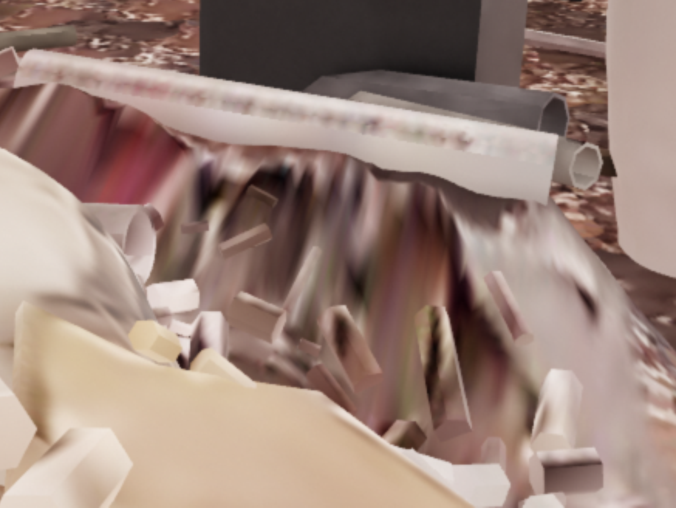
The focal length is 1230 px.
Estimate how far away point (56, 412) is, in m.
0.170
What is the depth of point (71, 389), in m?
0.179
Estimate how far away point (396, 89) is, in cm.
57.1
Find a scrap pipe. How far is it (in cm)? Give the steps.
Location: (472, 146)
Edge pixels: (15, 75), (553, 170)
Size in pixels = sqrt((553 - 15)^2 + (170 - 75)^2) = 546 px
True size: about 19.5 cm
Depth = focal length * true size / size in pixels = 1230 * 19.5 / 546 = 43.9 cm
